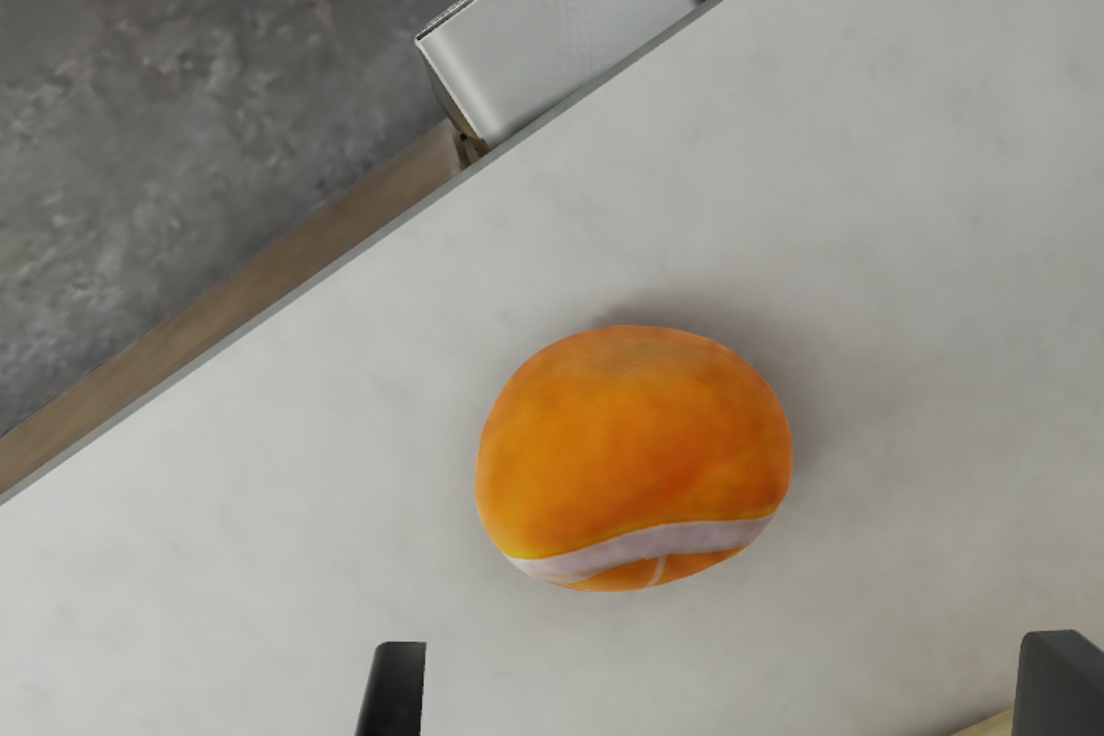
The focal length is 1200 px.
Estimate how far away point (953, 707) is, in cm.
25.9
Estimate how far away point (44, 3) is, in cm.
100.8
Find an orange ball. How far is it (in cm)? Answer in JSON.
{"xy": [620, 419], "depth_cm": 18.3}
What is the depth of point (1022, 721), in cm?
15.8
